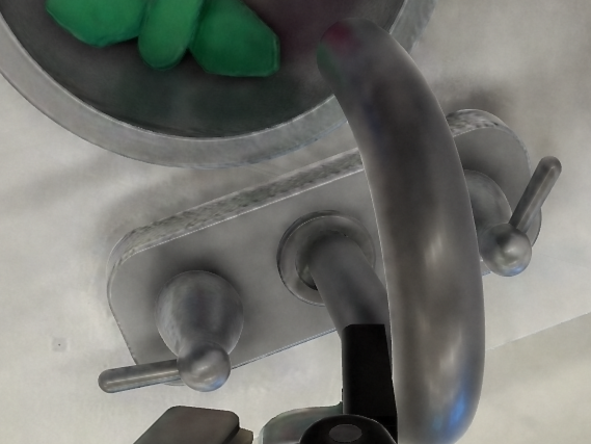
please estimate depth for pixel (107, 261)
approx. 342 millimeters
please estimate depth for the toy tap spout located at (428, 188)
approx. 183 millimeters
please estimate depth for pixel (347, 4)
approx. 358 millimeters
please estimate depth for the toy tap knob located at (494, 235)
approx. 291 millimeters
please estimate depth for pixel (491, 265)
approx. 293 millimeters
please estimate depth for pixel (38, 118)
approx. 323 millimeters
